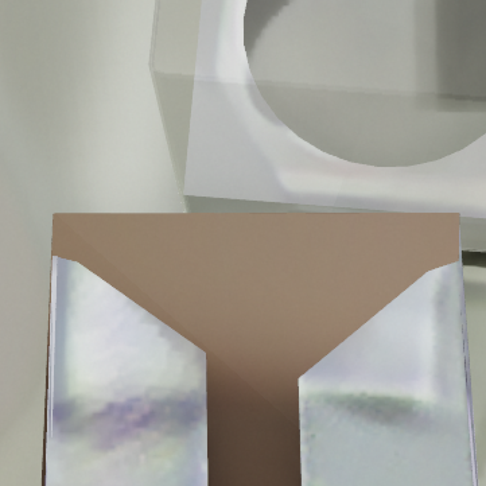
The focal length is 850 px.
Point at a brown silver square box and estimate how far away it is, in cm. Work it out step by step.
Pixel: (280, 413)
Edges: (44, 424), (473, 424)
Size in pixels = 473 - 44 = 429 px
Real size ≈ 7.4 cm
Distance = focal length * real size / size in pixels = 850 * 7.4 / 429 = 14.7 cm
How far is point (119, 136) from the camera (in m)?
0.230
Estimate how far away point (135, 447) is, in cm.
14.6
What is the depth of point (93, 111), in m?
0.231
